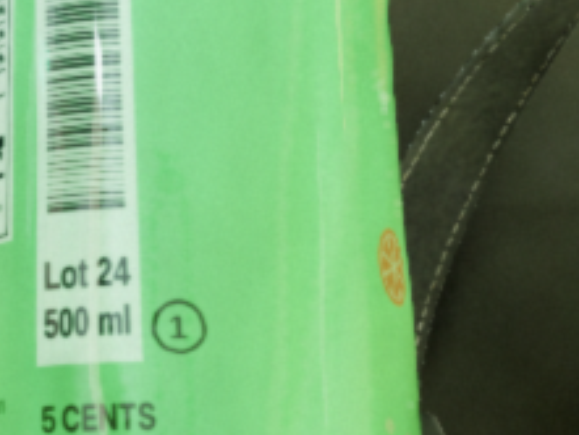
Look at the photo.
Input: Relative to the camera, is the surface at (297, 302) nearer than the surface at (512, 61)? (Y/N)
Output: Y
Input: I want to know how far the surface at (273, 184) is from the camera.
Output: Depth: 15.5 centimeters.
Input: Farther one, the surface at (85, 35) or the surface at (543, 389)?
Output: I'd go with the surface at (543, 389).
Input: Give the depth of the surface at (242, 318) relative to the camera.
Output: 14.9 centimeters from the camera.
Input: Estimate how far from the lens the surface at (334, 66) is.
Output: It's roughly 16.4 centimeters from the lens.
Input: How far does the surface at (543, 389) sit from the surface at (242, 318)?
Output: Around 32.2 centimeters.
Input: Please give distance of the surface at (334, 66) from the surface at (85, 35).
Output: About 3.3 centimeters apart.
